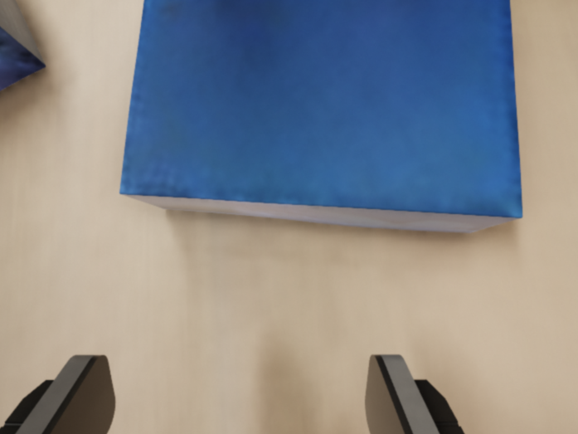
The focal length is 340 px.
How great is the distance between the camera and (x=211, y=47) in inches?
5.54

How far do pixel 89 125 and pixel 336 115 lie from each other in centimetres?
14.6

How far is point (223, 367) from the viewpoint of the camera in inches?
6.61

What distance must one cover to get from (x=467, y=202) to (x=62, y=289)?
0.197m

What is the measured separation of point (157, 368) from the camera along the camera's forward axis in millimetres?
170

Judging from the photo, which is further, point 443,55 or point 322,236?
point 322,236

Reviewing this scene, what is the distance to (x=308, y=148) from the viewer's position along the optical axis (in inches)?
5.23

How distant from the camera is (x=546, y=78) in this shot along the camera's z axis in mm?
170

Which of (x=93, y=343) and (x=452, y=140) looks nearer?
(x=452, y=140)

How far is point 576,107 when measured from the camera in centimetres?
16.7

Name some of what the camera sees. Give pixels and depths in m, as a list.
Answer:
- blue box (323, 132): 0.133 m

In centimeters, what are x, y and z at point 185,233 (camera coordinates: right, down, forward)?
(-5.5, 0.8, 17.6)

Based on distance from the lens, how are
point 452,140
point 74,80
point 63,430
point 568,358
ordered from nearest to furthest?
point 63,430 < point 452,140 < point 568,358 < point 74,80

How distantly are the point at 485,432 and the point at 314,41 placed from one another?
0.591 feet

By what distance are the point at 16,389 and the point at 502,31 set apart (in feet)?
0.915

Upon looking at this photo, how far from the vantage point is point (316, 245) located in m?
0.170

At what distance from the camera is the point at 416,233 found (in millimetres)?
167

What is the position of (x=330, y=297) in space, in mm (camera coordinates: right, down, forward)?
(19, 37, 167)
